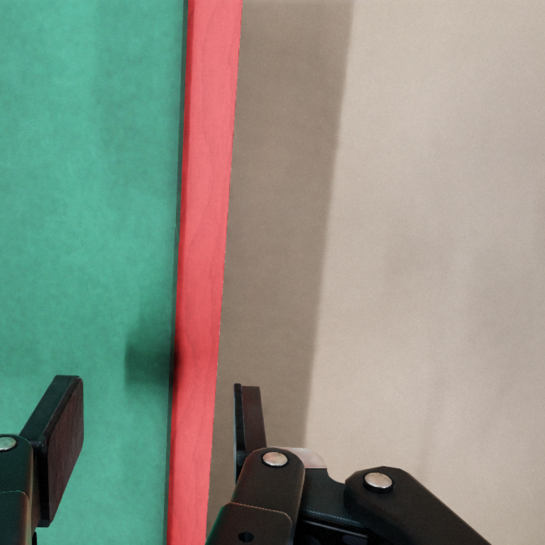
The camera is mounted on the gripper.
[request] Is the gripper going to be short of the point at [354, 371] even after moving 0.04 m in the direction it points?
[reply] yes
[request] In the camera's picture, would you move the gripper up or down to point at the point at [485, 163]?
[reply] up
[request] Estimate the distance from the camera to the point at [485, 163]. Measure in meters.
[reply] 0.244 m
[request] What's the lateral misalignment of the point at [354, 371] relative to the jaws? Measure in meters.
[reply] right 0.079 m
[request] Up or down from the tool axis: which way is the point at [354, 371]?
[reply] down
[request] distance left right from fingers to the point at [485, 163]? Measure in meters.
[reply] right 0.126 m
